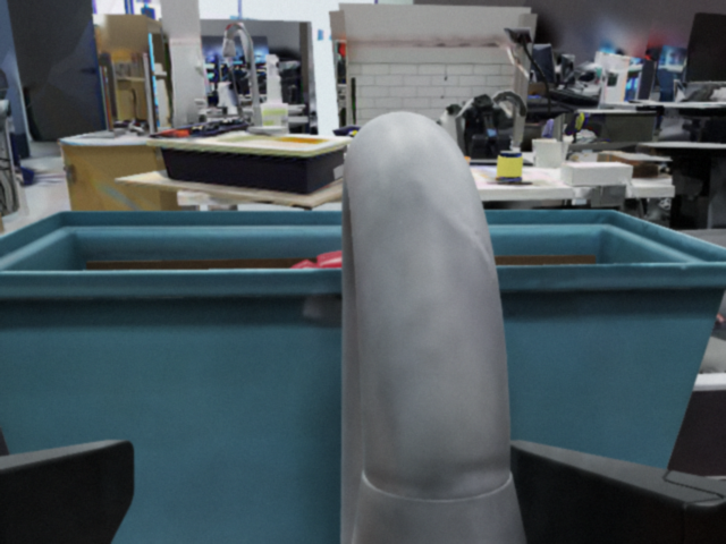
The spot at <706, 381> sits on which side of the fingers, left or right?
right
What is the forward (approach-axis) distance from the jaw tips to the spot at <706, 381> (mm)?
155
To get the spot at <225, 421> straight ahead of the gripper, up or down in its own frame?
down
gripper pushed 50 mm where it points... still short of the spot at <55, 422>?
yes
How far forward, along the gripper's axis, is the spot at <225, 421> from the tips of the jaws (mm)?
98
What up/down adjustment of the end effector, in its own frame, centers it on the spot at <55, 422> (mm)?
16 down
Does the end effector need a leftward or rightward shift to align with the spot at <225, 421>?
left
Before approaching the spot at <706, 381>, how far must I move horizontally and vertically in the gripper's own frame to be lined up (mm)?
159 right and 14 down
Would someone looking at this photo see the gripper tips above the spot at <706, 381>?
no
